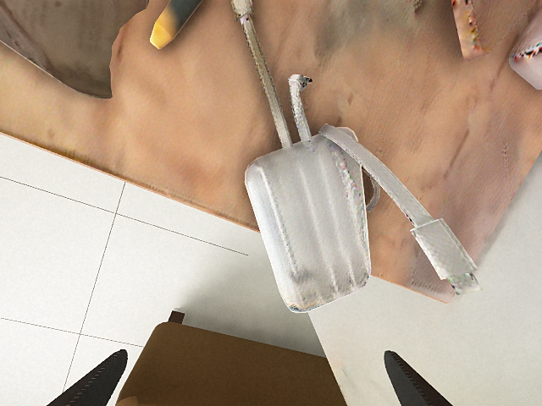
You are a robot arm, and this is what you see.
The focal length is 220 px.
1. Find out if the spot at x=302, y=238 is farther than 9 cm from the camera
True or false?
True
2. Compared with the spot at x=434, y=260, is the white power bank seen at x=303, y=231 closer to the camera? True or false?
False
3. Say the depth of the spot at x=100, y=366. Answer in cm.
The camera is 6.7 cm from the spot at x=100, y=366.
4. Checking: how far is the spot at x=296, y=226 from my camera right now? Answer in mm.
Around 121 mm.
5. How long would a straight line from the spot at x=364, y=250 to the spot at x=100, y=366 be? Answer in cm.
roughly 12.6 cm
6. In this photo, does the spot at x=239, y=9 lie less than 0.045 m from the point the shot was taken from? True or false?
False
